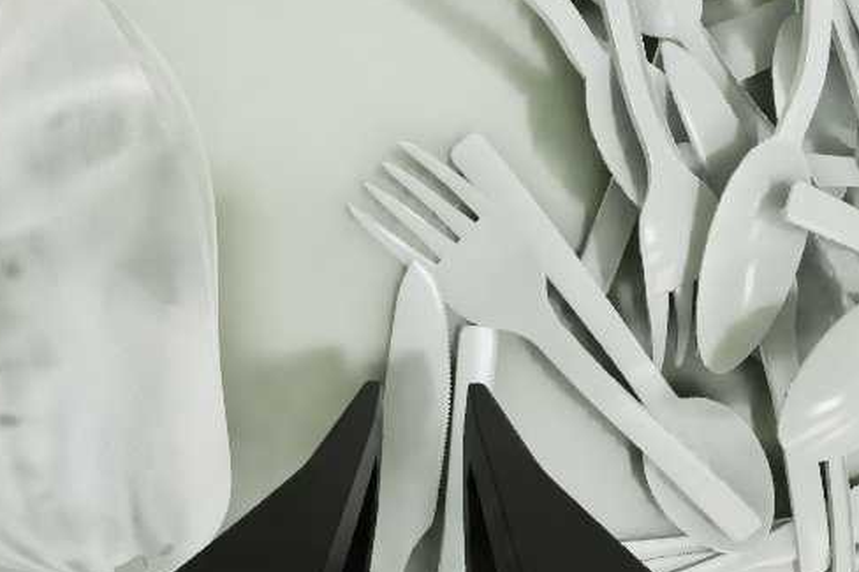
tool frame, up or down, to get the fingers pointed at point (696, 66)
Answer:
up
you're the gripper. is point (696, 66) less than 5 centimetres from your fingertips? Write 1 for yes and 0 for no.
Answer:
0
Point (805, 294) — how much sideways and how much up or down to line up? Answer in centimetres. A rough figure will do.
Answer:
right 10 and up 1
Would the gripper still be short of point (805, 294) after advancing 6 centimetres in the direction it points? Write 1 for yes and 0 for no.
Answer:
0
